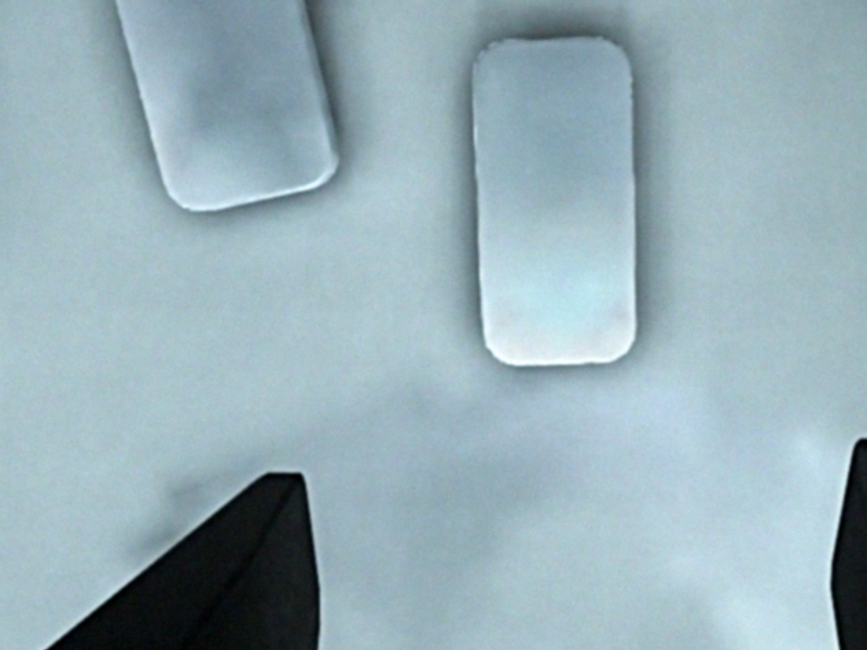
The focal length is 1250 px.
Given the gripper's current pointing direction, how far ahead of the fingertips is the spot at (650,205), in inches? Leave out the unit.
2.4
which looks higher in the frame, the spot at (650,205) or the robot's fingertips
the spot at (650,205)
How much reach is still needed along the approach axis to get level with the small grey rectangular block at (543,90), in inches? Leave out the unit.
2.4
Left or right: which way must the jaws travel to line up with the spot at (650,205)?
right
